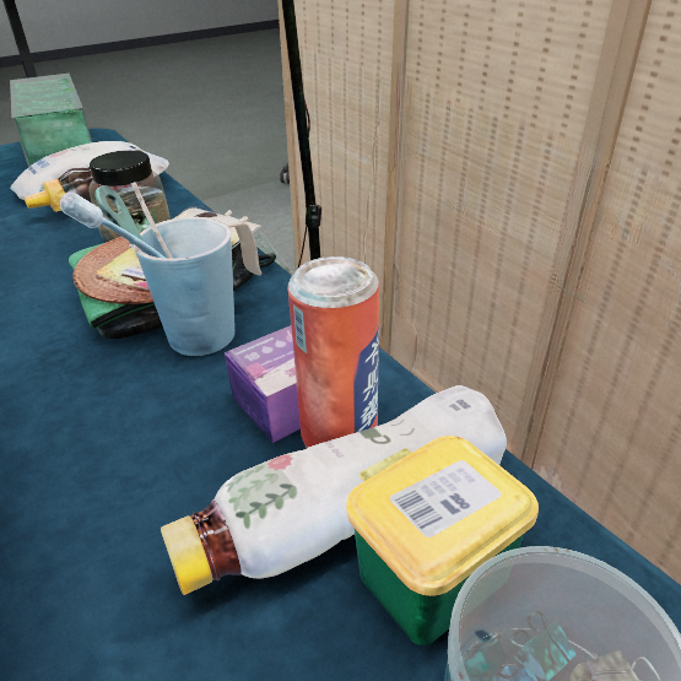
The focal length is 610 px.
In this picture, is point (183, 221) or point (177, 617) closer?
point (177, 617)

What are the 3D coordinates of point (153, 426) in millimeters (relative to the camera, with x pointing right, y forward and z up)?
(-147, 477, -67)

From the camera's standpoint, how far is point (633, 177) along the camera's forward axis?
0.881 meters

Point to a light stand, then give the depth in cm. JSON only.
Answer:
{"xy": [314, 239], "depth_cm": 116.7}

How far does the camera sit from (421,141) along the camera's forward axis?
1.279m

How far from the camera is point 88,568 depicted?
1.239ft

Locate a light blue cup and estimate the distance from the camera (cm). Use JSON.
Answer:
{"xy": [192, 302], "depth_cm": 50.5}

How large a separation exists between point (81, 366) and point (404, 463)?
335 millimetres

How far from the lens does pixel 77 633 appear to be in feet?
1.132

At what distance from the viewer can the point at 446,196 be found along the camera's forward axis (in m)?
1.267

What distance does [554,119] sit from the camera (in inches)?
38.46

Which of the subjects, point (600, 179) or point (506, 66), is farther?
point (506, 66)

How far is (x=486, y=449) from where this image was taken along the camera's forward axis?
389 millimetres

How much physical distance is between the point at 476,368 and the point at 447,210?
0.361 meters

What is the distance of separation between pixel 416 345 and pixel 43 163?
977 mm

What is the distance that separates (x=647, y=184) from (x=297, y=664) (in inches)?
31.89

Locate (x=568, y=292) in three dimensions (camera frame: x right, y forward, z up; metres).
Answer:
(0.398, 1.056, 0.084)

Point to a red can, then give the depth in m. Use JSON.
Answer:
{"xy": [319, 307], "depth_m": 0.353}

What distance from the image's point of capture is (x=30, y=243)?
0.737 meters

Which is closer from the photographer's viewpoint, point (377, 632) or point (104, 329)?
point (377, 632)
